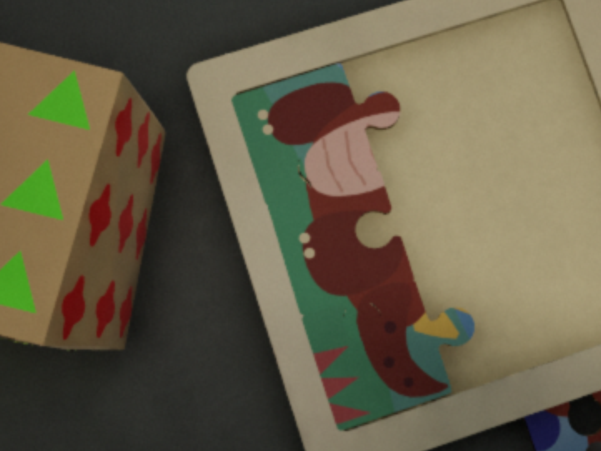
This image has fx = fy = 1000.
Estimate, in the real 3D scene, the distance from the wooden puzzle board at (573,277) to point (217,95).
a) 10.1 centimetres
b) 22.0 centimetres
a) 10.1 centimetres

How far off is the wooden puzzle board at (573,277) from whoever took this picture?
a) 24.7 centimetres
b) 54.1 centimetres
a) 24.7 centimetres

Tell me the distance from the viewpoint to point (225,290).
a) 25.3 centimetres
b) 12.9 centimetres
a) 25.3 centimetres

Work out how far point (233,92) is from the camera's viewpoint.
a) 25.6 centimetres
b) 12.2 centimetres
a) 25.6 centimetres

distance camera point (278,132)
a) 94.9 centimetres
b) 183.8 centimetres
c) 49.1 centimetres
d) 25.3 centimetres
d) 25.3 centimetres

how far away is point (481,398) from the camera in this shot
a) 14.9 centimetres
b) 24.1 centimetres
b) 24.1 centimetres

Tell me how far it is between point (481,398) and point (278,132).
a) 8.4 centimetres
b) 14.6 centimetres
a) 8.4 centimetres

